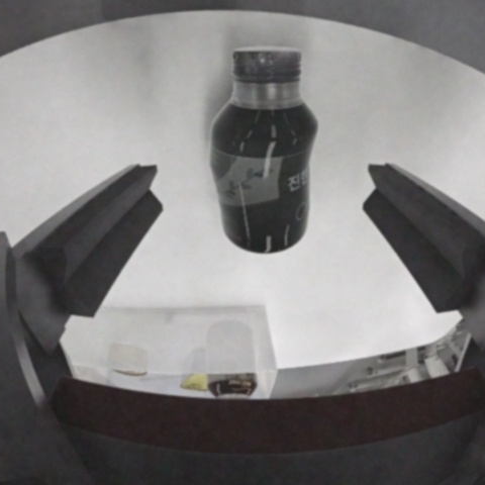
The breadth of the black bottle at (278, 184) is about 6.0 centimeters.
The distance from the camera to the black bottle at (278, 184) comes out to 15.3 centimeters.
